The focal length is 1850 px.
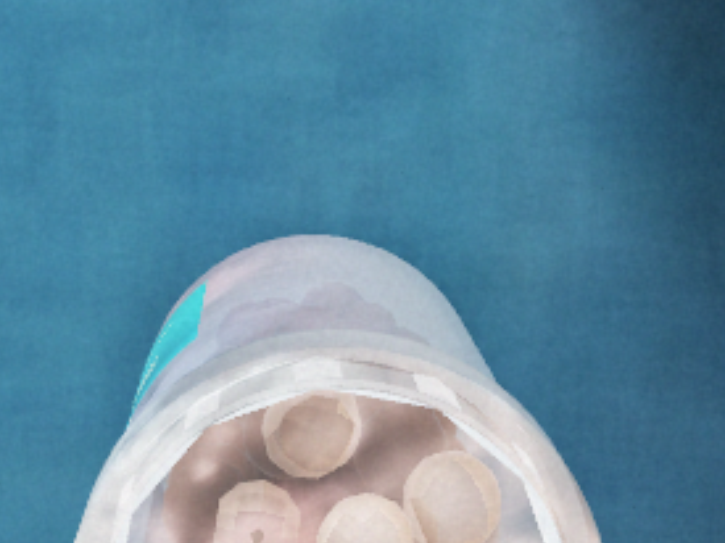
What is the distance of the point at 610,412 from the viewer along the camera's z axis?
0.975ft

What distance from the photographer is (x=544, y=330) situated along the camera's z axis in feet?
0.97

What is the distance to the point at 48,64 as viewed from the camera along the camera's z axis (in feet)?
0.93

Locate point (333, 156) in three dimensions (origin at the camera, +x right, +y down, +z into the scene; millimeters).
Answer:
(-5, -18, 288)

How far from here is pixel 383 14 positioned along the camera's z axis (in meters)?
0.28

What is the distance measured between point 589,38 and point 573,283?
0.126 ft

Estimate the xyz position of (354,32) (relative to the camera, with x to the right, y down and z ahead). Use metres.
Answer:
(-0.001, -0.037, 0.286)

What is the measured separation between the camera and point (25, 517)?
29.5 centimetres

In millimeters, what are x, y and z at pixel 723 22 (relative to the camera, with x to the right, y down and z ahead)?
(56, -38, 288)

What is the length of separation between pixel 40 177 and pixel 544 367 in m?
0.09

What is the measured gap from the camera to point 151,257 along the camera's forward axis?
0.949 feet

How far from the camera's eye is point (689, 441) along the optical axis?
299mm

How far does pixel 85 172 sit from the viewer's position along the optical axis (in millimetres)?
287

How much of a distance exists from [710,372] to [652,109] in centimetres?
4.3

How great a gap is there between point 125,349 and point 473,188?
0.198 ft

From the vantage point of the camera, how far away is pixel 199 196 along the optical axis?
0.946 ft
